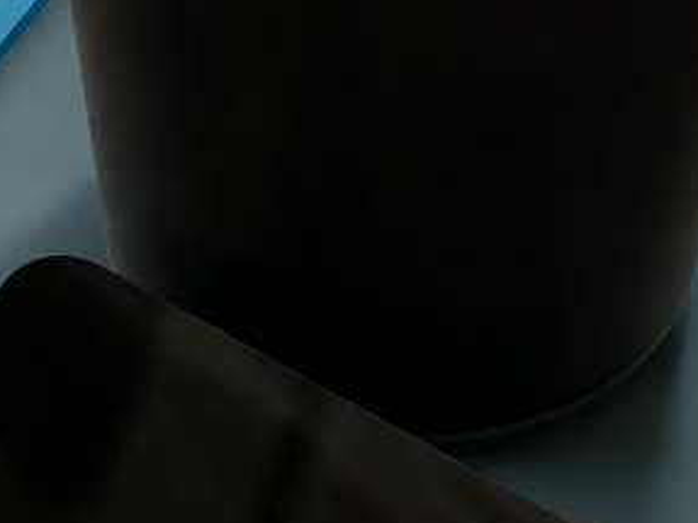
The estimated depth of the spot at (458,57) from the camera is 14 centimetres.
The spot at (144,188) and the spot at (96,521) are 5 centimetres apart.
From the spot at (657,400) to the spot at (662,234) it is 3 centimetres.
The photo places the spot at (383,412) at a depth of 18 centimetres.
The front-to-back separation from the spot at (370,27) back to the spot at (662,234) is 4 centimetres.
